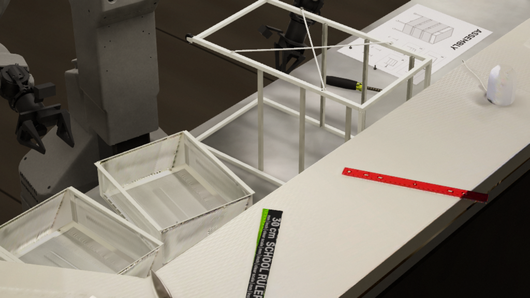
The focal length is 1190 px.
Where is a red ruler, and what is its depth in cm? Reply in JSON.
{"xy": [437, 189], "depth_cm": 243.7}
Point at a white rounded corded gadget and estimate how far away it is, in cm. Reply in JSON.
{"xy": [501, 79], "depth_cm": 266.8}
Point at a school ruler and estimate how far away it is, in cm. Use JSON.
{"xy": [269, 235], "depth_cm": 231.2}
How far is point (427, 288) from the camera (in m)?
2.88
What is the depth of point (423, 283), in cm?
284.7
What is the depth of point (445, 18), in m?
3.71
